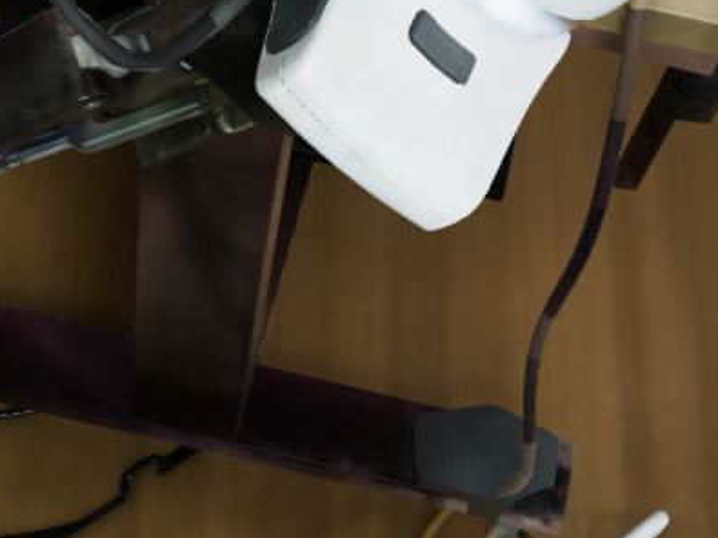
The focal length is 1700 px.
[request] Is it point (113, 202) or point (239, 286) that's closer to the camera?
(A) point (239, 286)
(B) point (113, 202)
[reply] A
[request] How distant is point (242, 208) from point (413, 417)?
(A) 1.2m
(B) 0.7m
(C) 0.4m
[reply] C
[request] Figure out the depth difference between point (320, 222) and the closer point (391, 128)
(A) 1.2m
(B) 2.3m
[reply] A
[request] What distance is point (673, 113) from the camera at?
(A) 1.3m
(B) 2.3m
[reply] A
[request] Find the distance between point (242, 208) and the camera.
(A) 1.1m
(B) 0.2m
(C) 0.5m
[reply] A
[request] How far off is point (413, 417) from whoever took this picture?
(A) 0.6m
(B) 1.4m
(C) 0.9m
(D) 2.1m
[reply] B
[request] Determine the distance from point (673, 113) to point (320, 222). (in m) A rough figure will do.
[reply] 0.4m
